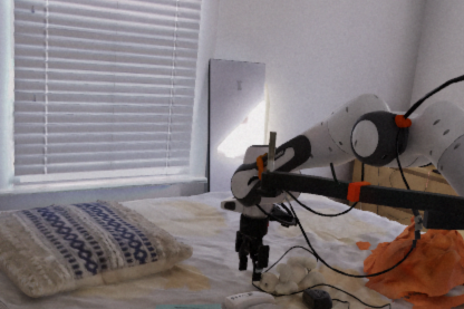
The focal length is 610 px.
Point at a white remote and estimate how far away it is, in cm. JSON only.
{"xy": [258, 297], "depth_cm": 162.0}
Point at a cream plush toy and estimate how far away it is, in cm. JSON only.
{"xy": [292, 278], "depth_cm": 174.9}
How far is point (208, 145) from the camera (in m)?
2.967
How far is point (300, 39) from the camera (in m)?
3.274
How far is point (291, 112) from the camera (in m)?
3.368
